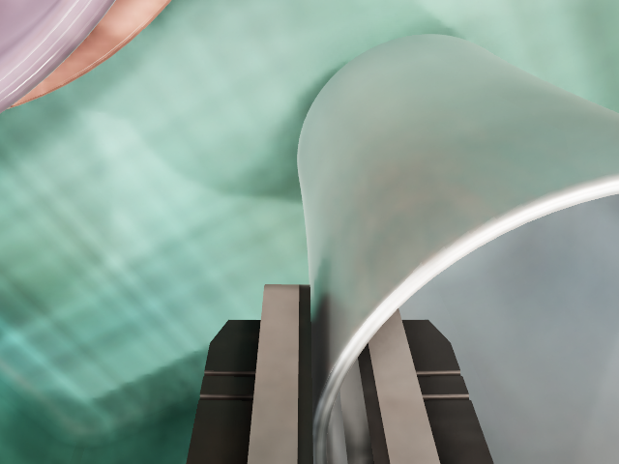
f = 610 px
| measured depth of point (344, 190) (m) | 0.099 |
| point (476, 373) distance from lens (m) | 0.133 |
| camera depth of point (380, 128) (m) | 0.105 |
| point (107, 369) depth value (m) | 0.216 |
| Euclidean distance point (344, 190) to point (591, 77) (m) | 0.105 |
| closer to camera (point (336, 444) vs point (133, 384)) | point (336, 444) |
| depth to point (591, 77) (m) | 0.169 |
